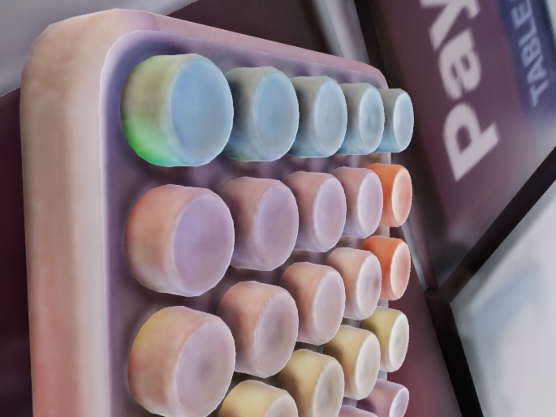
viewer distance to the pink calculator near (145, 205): 82 mm
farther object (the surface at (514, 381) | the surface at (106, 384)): The surface at (514, 381)
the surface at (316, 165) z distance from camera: 129 mm
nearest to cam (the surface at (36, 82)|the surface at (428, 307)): The surface at (36, 82)
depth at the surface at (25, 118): 81 mm
